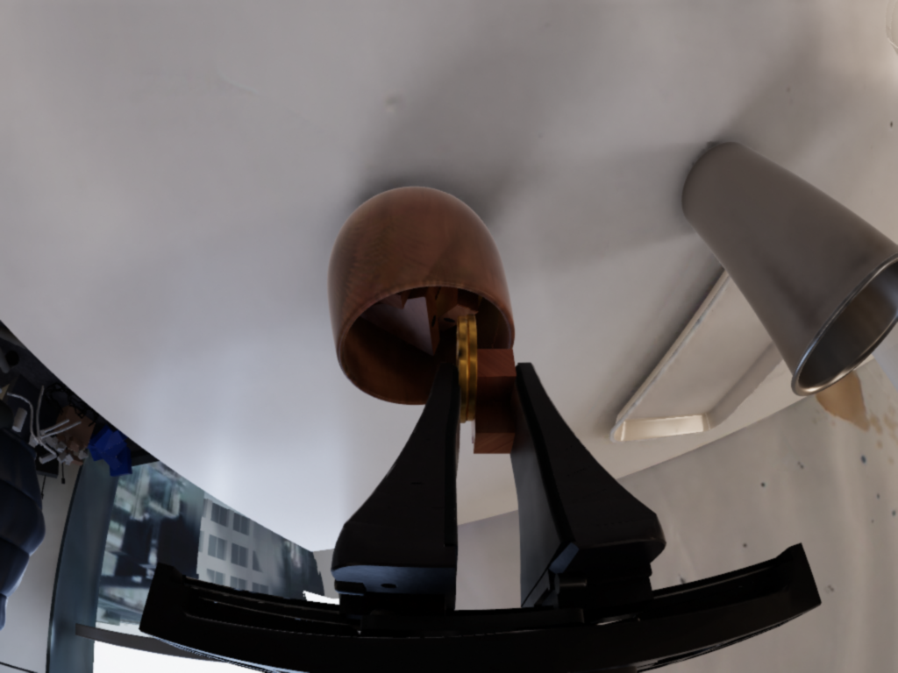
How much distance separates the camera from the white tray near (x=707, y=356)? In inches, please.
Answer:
13.2 inches
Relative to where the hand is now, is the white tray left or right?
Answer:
Right
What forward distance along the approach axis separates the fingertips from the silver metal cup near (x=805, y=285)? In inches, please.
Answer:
0.6 inches
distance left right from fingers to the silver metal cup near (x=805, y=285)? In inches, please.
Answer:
5.1 inches right
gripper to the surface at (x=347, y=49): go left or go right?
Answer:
Left
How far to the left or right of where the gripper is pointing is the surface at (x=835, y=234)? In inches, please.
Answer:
5.7 inches right
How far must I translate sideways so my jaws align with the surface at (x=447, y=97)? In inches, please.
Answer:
0.5 inches left
